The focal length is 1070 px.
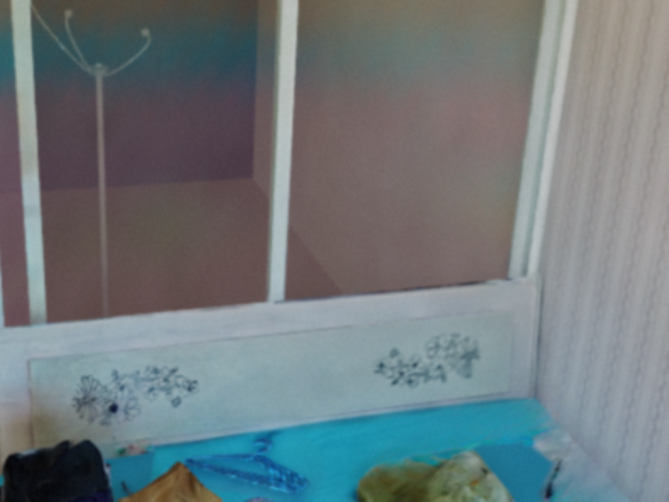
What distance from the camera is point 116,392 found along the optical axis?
10.625 ft

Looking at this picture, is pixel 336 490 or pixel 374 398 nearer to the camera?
pixel 336 490

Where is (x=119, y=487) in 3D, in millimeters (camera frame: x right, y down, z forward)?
(-648, 711, 3189)

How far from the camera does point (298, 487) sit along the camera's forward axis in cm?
321.3

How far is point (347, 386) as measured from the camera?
137.96 inches

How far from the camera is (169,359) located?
3.266 m

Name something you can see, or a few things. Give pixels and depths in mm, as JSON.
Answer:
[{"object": "dark folded garment", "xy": [38, 470], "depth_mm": 2783}]

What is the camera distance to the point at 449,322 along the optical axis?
356.6 centimetres

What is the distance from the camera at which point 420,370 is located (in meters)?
3.579

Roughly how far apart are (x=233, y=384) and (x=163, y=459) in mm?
319

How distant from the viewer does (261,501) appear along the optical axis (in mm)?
3157

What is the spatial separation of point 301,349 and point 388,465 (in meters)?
0.455

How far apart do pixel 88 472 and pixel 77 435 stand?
0.467 metres

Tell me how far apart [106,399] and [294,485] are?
0.630 meters

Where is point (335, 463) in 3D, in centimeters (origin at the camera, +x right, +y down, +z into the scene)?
(0.2, 66.9, 336.3)

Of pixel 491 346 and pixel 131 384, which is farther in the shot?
pixel 491 346

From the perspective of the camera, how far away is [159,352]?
3.249 meters

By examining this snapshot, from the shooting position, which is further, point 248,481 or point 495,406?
point 495,406
